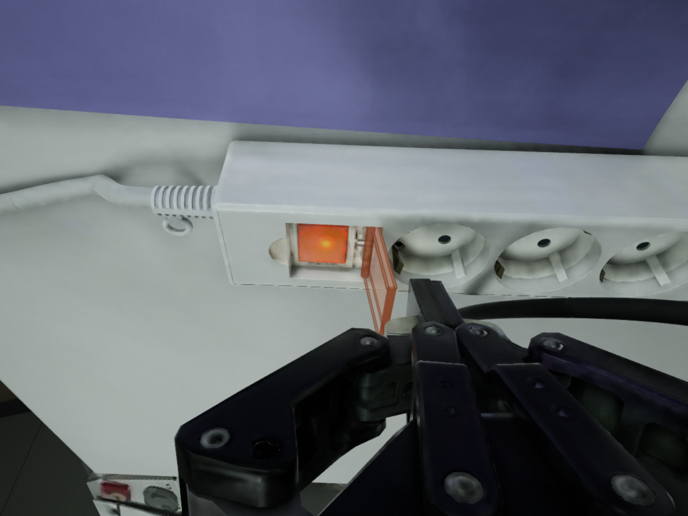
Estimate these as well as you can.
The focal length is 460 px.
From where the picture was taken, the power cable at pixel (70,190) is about 196 mm away.
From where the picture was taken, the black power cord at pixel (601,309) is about 132 mm away.
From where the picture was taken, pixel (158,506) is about 1130 mm away.
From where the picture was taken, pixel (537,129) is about 178 mm away.
